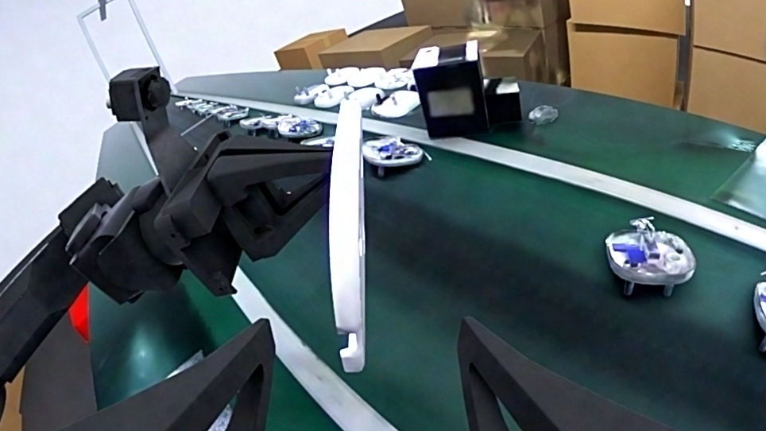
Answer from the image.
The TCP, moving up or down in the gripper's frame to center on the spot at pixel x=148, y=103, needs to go 6.5 cm up.
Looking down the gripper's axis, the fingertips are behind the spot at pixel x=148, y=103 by 9.2 cm.
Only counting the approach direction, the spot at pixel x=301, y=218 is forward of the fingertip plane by 10.5 cm.
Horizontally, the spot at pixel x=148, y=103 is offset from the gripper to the left.
